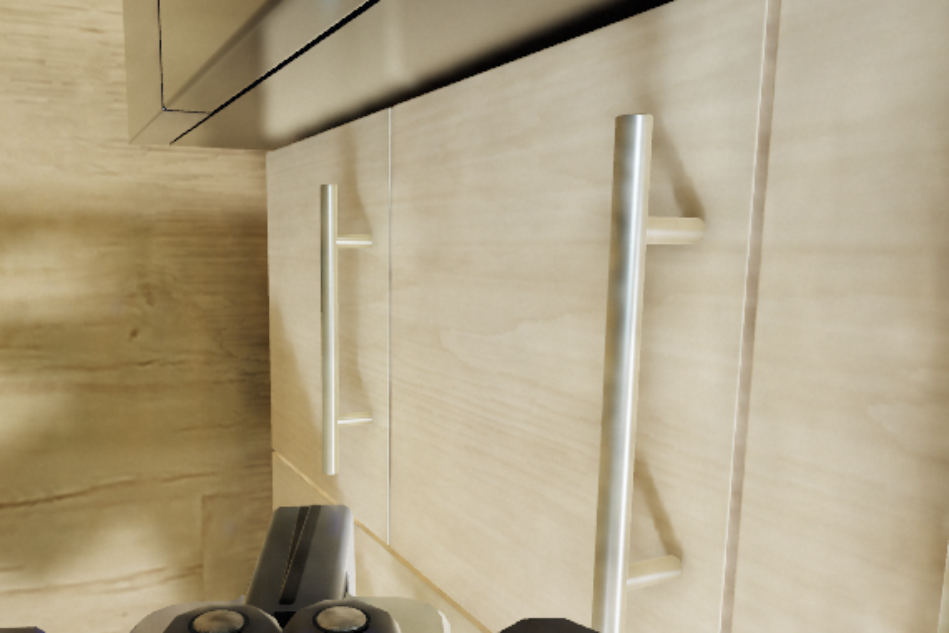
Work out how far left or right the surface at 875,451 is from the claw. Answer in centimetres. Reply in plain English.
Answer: The sideways correction needed to align the end effector with the surface at 875,451 is 15.5 cm to the right.
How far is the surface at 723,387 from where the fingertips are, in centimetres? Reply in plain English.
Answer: The distance separating the surface at 723,387 from the fingertips is 20.6 cm.
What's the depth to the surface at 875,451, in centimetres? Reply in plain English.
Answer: The estimated depth of the surface at 875,451 from the camera is 23.0 cm.
